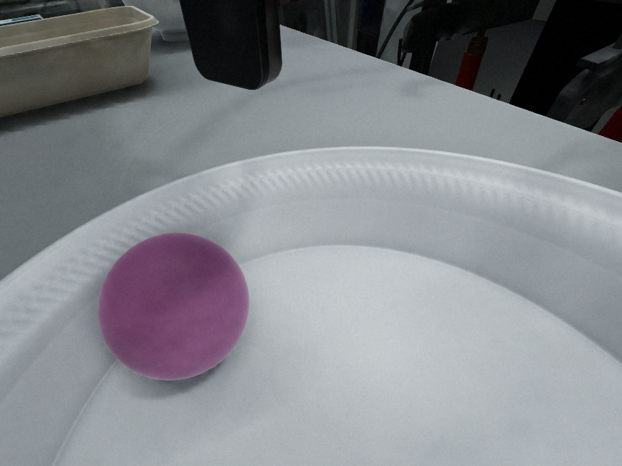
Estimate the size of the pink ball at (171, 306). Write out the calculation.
Physical span ≈ 3.6 cm
Edges: (97, 306), (248, 306)
Span in the image = 248 − 97 = 151 px
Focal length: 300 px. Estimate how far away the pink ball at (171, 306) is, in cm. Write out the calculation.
Depth = focal length × physical span / span in the image = 300 × 3.6 / 151 = 7.2 cm
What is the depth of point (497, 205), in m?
0.103
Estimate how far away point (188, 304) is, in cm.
6.6
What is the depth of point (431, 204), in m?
0.112
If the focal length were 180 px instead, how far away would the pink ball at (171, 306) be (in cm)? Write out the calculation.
Depth = focal length × physical span / span in the image = 180 × 3.6 / 151 = 4.3 cm
